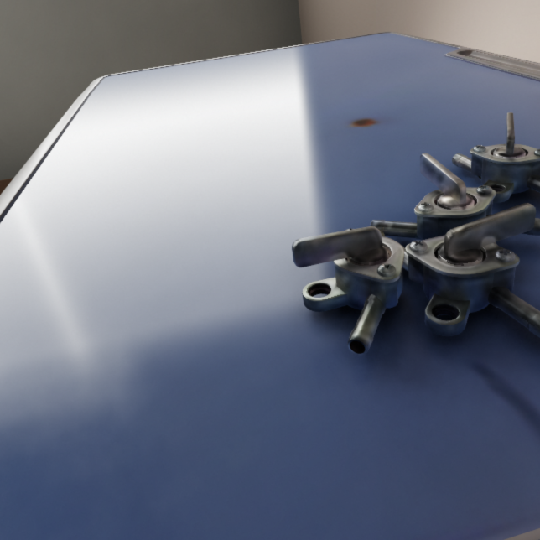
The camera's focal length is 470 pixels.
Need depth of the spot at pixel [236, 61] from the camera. 21.2 inches
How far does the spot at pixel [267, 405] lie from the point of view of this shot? 4.6 inches
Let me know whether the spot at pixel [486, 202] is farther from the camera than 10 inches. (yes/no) no
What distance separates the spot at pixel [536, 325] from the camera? 4.6 inches
